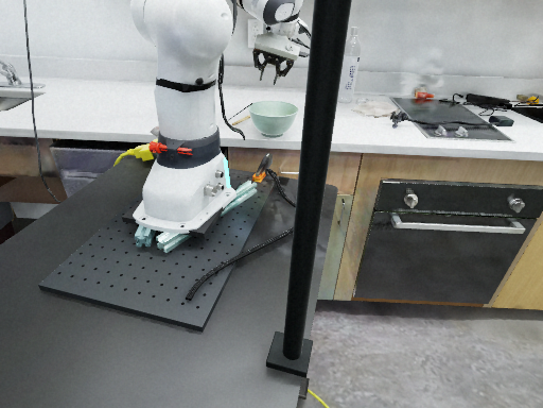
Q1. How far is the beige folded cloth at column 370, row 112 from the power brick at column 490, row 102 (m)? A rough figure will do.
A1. approx 0.6 m

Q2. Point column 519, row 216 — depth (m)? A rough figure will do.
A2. Point column 519, row 216 sits about 1.2 m away.

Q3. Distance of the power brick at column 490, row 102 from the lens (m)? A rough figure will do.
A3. The depth is 1.5 m.

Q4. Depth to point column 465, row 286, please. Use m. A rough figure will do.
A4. About 1.4 m from the camera.

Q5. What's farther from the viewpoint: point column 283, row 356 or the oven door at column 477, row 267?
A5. The oven door at column 477, row 267 is the more distant one.

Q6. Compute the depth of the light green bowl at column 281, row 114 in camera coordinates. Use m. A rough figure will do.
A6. Maybe 1.2 m.

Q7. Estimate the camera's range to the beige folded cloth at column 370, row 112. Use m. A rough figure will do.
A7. Estimated at 1.3 m.

